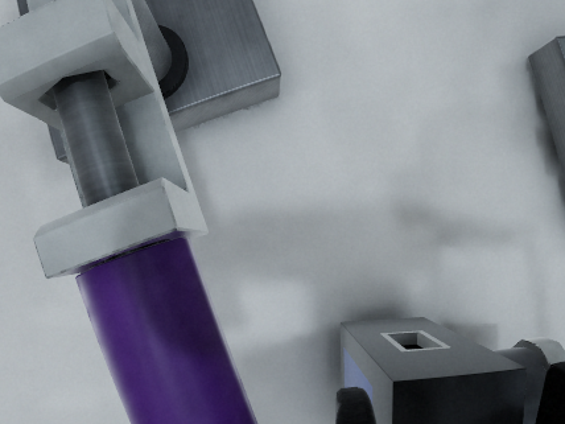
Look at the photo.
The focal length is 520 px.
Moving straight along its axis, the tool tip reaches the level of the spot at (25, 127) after 10.3 cm.
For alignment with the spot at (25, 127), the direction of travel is left.
